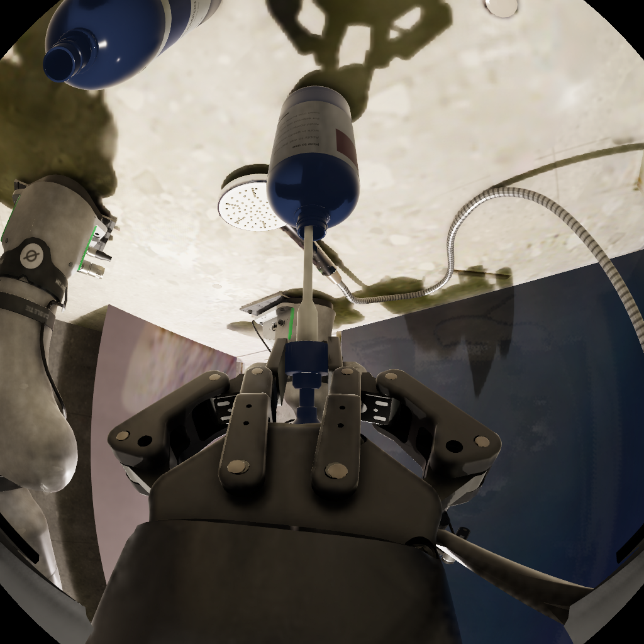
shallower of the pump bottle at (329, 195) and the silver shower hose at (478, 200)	the pump bottle
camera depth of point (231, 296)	69.1 centimeters
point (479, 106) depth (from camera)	20.7 centimeters
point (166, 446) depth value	8.1 centimeters
